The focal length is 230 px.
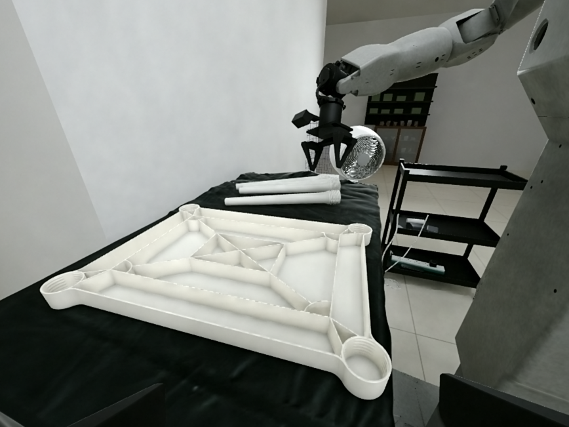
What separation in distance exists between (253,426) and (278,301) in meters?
0.184

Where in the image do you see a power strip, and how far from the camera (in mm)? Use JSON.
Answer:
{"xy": [420, 265], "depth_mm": 1514}

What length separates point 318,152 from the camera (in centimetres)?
63.7

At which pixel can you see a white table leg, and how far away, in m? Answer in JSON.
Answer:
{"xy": [291, 189], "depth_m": 0.947}

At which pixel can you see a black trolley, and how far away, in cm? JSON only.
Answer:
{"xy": [459, 269], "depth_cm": 152.2}

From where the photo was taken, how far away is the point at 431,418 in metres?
0.525

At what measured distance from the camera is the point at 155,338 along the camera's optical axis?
0.344 meters

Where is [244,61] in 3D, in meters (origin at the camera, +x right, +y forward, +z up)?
(-0.193, 1.109, 0.720)

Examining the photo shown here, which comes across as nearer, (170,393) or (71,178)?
(170,393)

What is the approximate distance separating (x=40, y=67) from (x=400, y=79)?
792 millimetres

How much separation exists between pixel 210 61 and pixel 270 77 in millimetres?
605

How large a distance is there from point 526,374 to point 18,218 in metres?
1.198

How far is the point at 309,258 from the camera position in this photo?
0.534 meters

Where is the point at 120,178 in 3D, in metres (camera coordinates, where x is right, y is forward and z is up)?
(-0.436, 0.609, 0.093)

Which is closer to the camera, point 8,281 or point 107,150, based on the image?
point 107,150

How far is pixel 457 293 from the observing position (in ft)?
4.783

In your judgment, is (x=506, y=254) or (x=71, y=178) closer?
(x=506, y=254)

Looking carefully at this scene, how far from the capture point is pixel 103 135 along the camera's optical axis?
21.95 inches

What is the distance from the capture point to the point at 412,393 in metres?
0.705

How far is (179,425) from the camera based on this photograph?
0.805 feet
